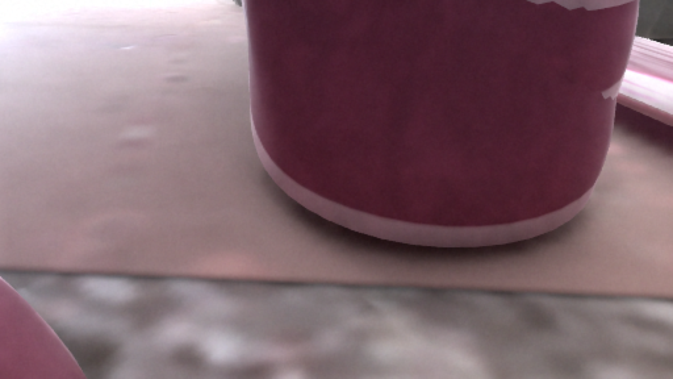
Depth-wise, of the spot at (665,83) and the spot at (331,36), the nearer is the spot at (331,36).
The distance from the camera to the spot at (518,32) is 12 centimeters.
The depth of the spot at (313,21) is 13 centimeters.
The spot at (312,137) appears at a camera distance of 14 centimeters.
The spot at (329,115) lies at roughly 14 centimeters from the camera.
Measured from the camera, the spot at (531,94) is 13 centimeters away.
